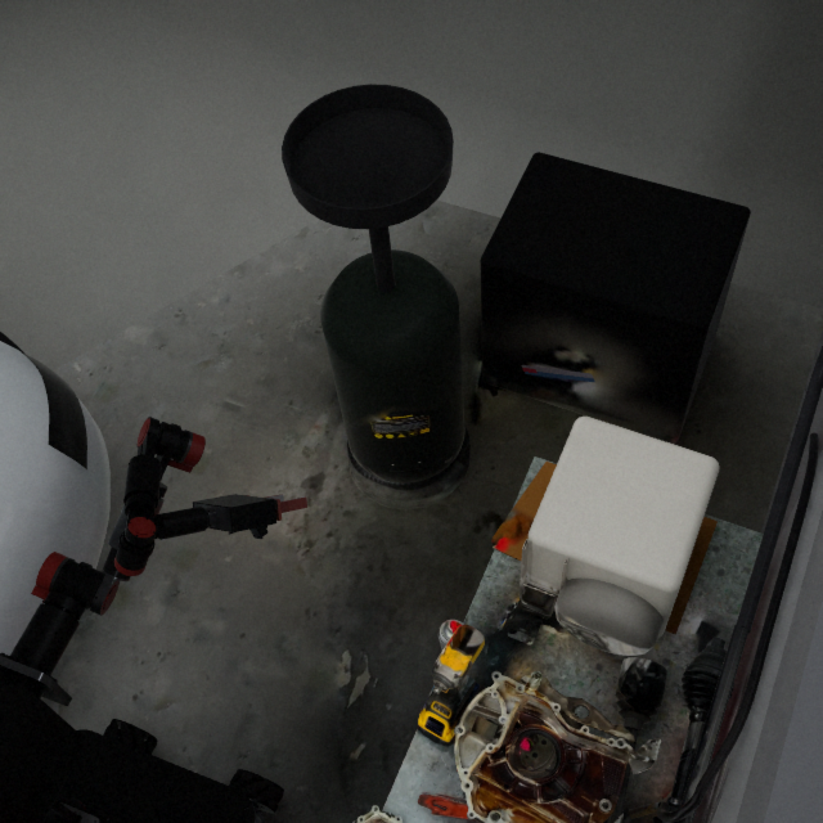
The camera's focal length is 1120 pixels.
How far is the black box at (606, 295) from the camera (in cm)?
328.3
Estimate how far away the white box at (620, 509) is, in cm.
237.6
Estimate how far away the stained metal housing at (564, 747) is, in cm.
220.2
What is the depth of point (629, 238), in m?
3.32
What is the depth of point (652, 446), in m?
2.37
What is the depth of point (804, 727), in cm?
150.5
